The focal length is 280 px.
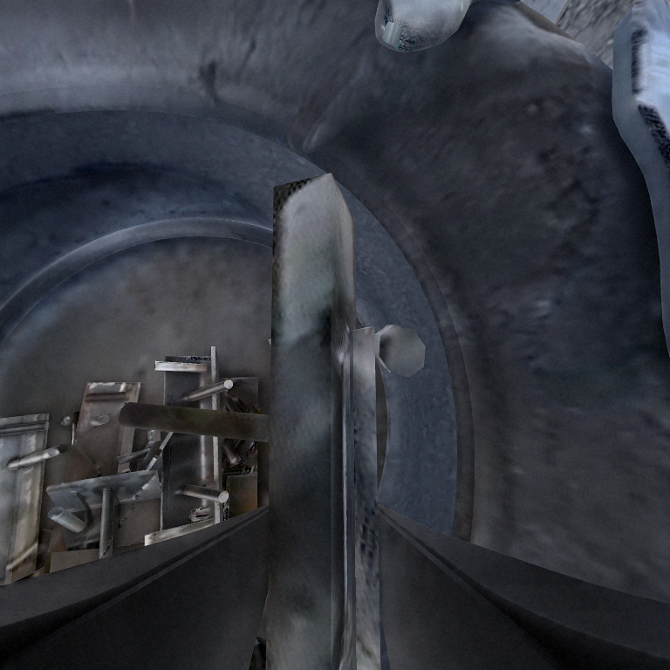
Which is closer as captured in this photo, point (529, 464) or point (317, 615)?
point (317, 615)

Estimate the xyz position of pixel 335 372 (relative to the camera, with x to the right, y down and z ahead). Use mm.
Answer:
(0, 9, 70)

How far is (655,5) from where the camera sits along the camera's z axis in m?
0.115

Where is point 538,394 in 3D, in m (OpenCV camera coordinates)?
(0.083, 0.024, 0.115)

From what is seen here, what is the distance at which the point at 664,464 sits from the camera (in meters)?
0.091

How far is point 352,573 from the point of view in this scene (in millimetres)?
72

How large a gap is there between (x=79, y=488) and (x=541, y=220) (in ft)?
1.129

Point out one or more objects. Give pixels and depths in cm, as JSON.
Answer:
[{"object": "metal bracket", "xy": [314, 415], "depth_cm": 6.8}]

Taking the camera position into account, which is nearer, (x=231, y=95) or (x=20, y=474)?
(x=231, y=95)

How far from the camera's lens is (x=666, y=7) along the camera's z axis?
0.378 ft

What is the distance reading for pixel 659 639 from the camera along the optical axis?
0.015m

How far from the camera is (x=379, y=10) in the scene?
8.4 cm

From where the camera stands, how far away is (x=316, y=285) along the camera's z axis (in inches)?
2.77

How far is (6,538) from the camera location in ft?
0.797

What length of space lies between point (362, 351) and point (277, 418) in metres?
0.028

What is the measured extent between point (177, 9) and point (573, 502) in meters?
0.299

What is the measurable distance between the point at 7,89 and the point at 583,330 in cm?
32.5

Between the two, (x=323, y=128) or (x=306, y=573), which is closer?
(x=306, y=573)
